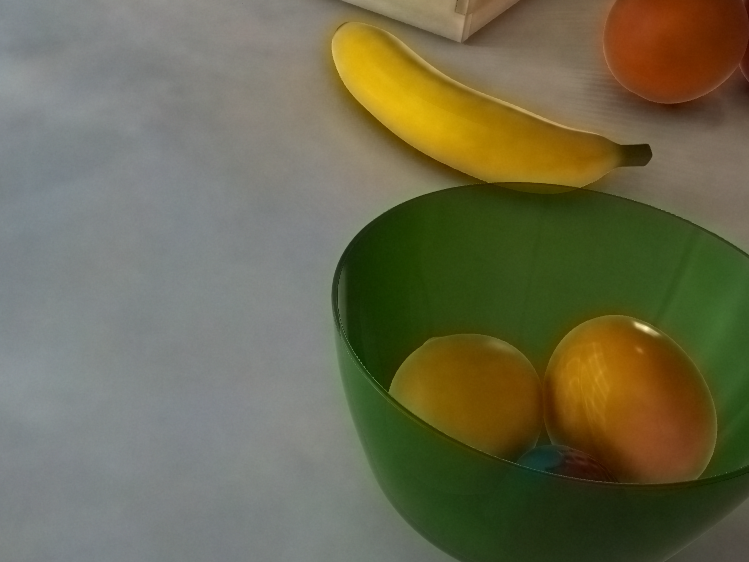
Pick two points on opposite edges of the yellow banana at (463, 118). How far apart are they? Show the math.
Physical size ~ 15.0 cm
Opposite edges: (335, 63), (600, 177)
Size in pixels = sqrt((600 - 335)**2 + (177 - 63)**2) = 288 px
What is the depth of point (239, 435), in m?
0.48
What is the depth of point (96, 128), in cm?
64.6
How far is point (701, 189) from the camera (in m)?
0.62
